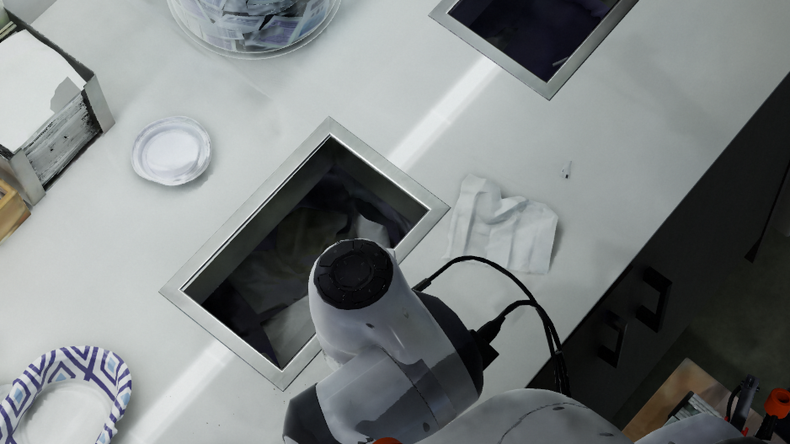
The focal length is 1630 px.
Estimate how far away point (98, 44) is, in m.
1.945
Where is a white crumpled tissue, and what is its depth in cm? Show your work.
Pixel: (483, 209)
Edge pixels: (452, 215), (554, 234)
Size in pixels = √((554 − 452)² + (234 − 215)²) = 104 px
Real size ≈ 12.0 cm
Depth = focal length × real size ÷ size in pixels = 1630 × 12.0 ÷ 104 = 188.1 cm
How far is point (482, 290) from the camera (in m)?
1.839
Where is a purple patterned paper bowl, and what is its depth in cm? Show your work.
Pixel: (56, 393)
Edge pixels: (6, 397), (111, 438)
Size in pixels = √((111 − 6)² + (438 − 397)²) = 113 px
Real size ≈ 12.0 cm
Depth = focal length × real size ÷ size in pixels = 1630 × 12.0 ÷ 113 = 173.1 cm
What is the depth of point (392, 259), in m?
1.383
